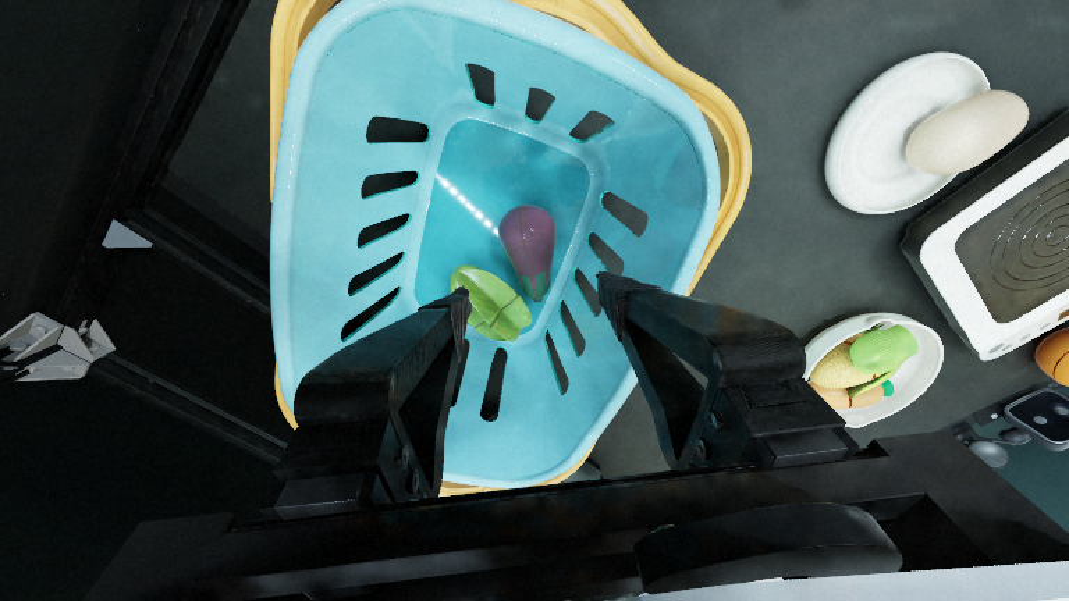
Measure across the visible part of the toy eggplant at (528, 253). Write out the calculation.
True span ≈ 3.5 cm
Opposite edges: (506, 253), (553, 253)
Apparent span = 553 − 506 = 47 px
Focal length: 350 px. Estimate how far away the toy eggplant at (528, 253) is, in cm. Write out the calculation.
Distance = focal length × true span / apparent span = 350 × 3.5 / 47 = 26.1 cm
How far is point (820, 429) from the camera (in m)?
0.07
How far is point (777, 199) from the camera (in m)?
0.28
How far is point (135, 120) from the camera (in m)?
0.23
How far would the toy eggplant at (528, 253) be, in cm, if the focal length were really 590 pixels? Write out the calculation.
Distance = focal length × true span / apparent span = 590 × 3.5 / 47 = 43.9 cm
